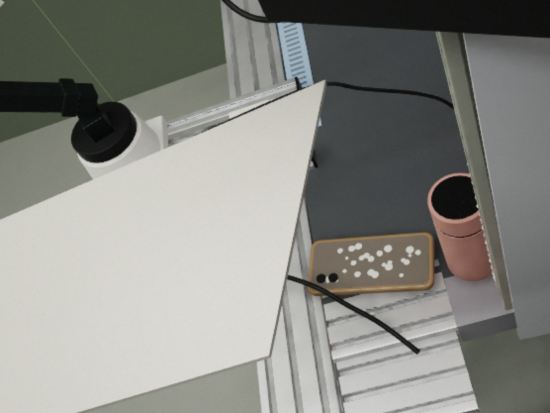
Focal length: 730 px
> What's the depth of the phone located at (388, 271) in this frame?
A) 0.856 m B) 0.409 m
A) 0.856 m
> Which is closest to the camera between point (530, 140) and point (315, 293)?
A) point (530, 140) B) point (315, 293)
A) point (530, 140)
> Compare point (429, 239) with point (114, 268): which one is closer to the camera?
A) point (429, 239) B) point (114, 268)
B) point (114, 268)
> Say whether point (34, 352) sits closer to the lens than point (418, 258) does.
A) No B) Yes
B) Yes
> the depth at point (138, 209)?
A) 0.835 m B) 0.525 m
B) 0.525 m
